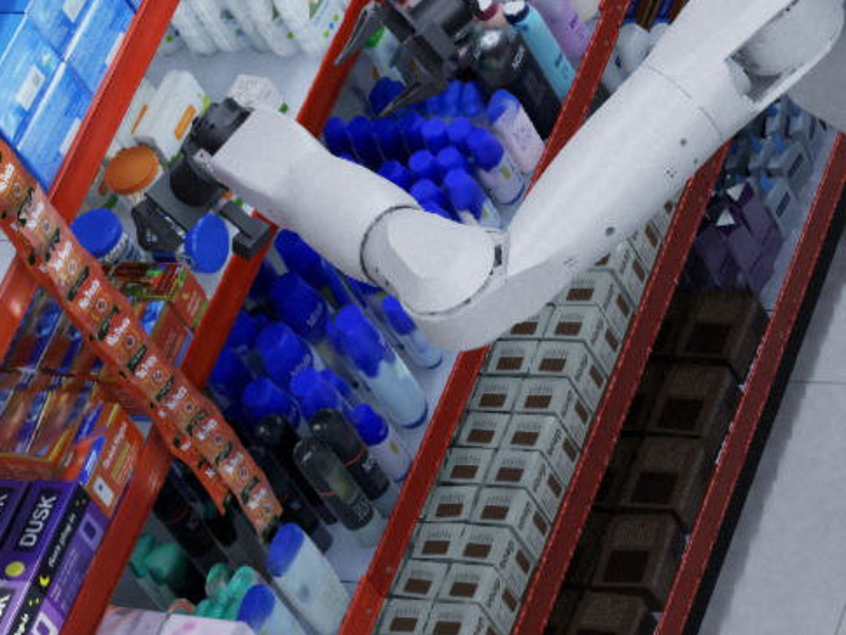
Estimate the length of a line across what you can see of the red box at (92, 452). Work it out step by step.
Physical size ≈ 8.0 cm
Opposite edges: (68, 441), (130, 470)
Apparent size = sqrt((130 - 68)^2 + (470 - 441)^2) = 68 px
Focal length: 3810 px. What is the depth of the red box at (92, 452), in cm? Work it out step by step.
Depth = focal length * physical size / apparent size = 3810 * 8.0 / 68 = 448.2 cm
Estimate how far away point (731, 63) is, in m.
3.821
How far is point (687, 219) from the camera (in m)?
5.057
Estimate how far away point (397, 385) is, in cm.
452.0
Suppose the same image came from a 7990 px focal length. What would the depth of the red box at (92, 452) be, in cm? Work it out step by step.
Depth = focal length * physical size / apparent size = 7990 * 8.0 / 68 = 940.0 cm
